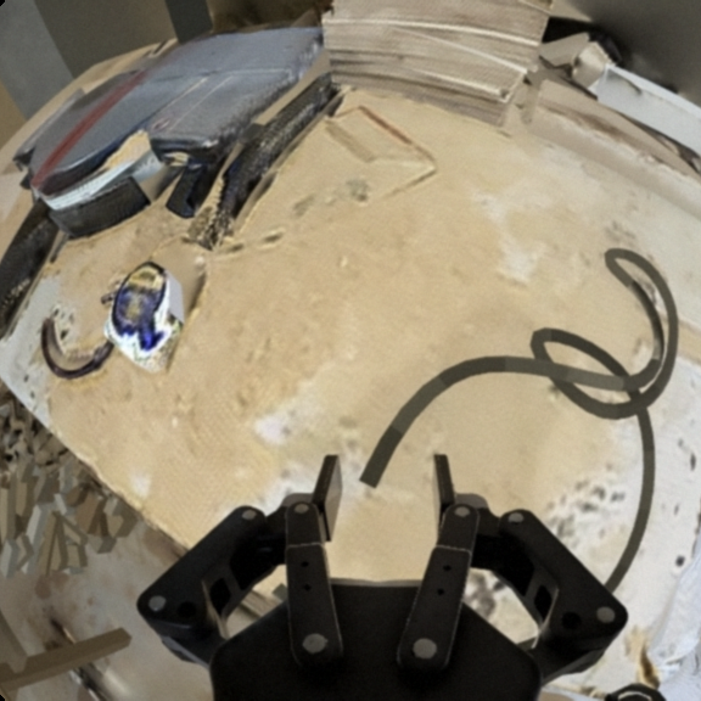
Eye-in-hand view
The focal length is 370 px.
<question>Please say whether pixel (482, 0) lies to the right of the robot's hand.</question>
<answer>yes</answer>
<question>how much left or right till im lined up with the cord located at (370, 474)</question>
<answer>0.009 meters left</answer>
<question>what's the forward distance to the cord from the fingertips along the tool axis</question>
<answer>0.011 meters</answer>
<question>How far should I advance the hand so its fingertips are level with pixel (539, 21)?</question>
<answer>0.116 meters</answer>
